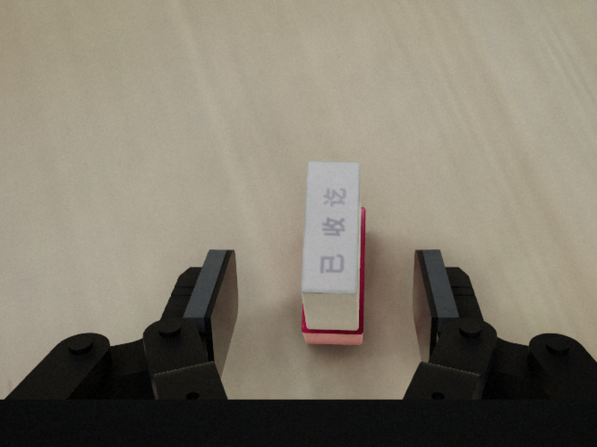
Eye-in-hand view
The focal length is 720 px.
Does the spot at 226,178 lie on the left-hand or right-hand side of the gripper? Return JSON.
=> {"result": "left"}
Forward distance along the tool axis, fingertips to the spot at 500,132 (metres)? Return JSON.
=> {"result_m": 0.062}
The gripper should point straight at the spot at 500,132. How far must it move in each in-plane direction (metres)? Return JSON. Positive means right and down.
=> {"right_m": 0.060, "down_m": -0.024}
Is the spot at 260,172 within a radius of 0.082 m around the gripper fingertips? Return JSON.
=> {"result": true}
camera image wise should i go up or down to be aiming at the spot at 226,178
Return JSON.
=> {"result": "up"}
